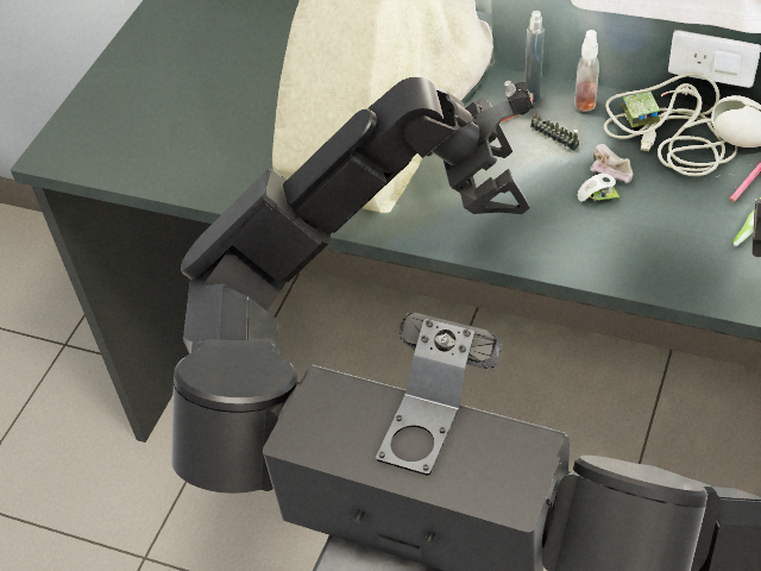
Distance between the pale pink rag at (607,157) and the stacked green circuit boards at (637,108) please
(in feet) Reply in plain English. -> Just about 0.3 ft.
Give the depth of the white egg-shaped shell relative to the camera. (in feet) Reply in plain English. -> It's about 5.8 ft away.
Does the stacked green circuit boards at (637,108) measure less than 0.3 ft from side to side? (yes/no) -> yes
